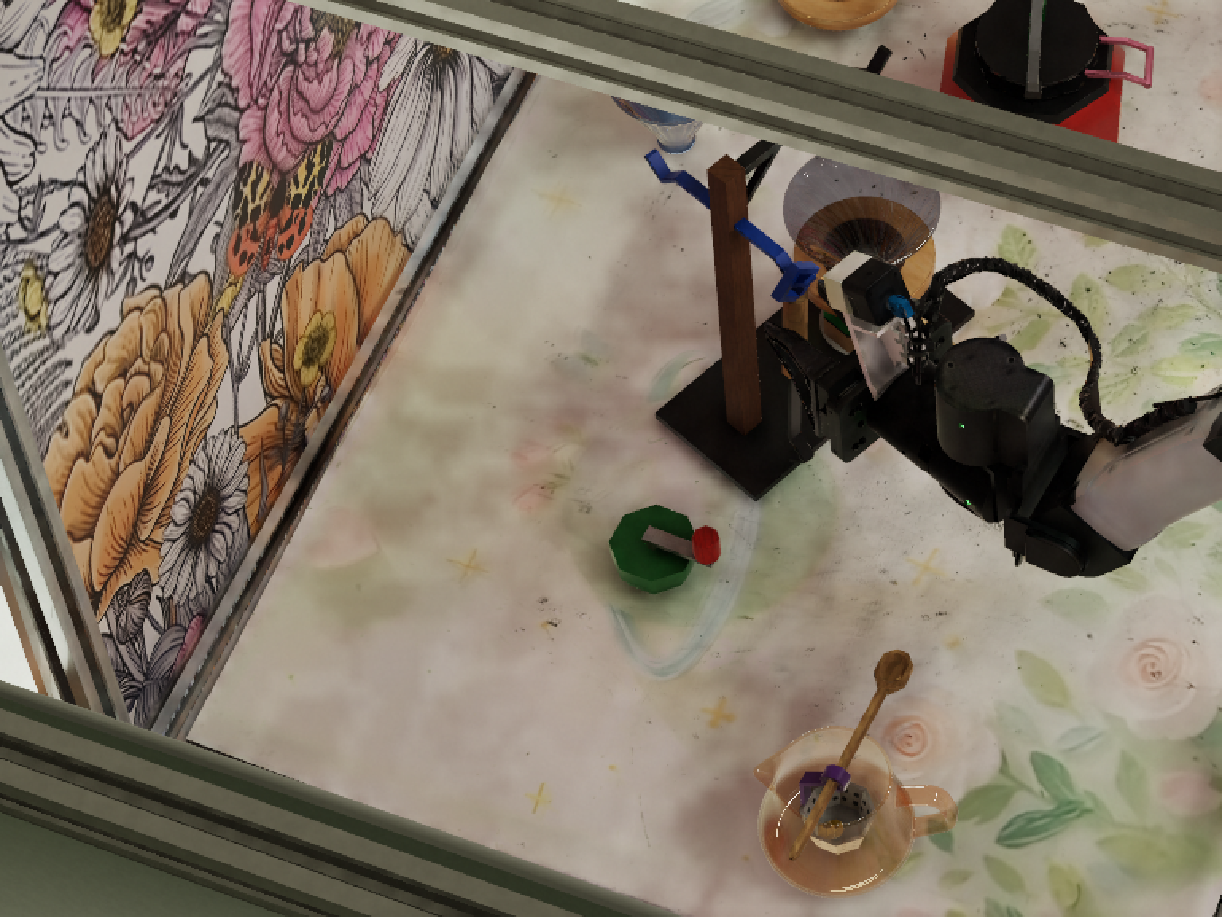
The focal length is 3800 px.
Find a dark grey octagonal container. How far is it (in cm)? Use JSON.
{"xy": [1027, 91], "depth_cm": 273.8}
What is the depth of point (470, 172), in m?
2.91
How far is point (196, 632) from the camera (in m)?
2.71
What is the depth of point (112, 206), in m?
2.36
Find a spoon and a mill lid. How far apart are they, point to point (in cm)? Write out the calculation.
Spoon: pixel (888, 671), depth ~ 252.2 cm
Mill lid: pixel (640, 540), depth ~ 266.5 cm
Difference across the image ~ 18.4 cm
Depth difference = 266.5 - 252.2 = 14.3 cm
Total distance = sqrt(difference across the image**2 + depth difference**2) = sqrt(18.4**2 + 14.3**2) = 23.3 cm
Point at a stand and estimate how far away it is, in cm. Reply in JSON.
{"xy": [731, 424], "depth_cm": 273.6}
